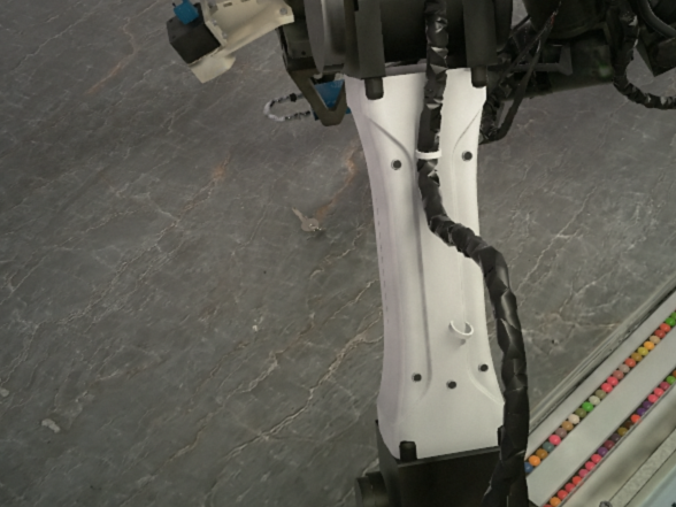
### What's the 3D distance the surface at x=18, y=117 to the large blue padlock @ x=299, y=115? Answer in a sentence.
The actual distance between the surface at x=18, y=117 and the large blue padlock @ x=299, y=115 is close to 281 mm.

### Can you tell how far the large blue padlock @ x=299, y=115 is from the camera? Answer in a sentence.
From the lens, the large blue padlock @ x=299, y=115 is about 867 mm away.

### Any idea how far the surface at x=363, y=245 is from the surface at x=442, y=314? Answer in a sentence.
The straight-line distance between the surface at x=363, y=245 and the surface at x=442, y=314 is 339 mm.

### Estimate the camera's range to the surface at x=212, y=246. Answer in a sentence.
The depth of the surface at x=212, y=246 is 873 mm.

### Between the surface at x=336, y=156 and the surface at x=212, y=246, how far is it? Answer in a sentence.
distance from the surface at x=212, y=246 to the surface at x=336, y=156 is roughly 146 mm

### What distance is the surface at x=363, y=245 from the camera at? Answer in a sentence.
Relative to the camera, the surface at x=363, y=245 sits at a depth of 874 mm.

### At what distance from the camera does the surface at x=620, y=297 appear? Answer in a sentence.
The camera is separated from the surface at x=620, y=297 by 837 mm.

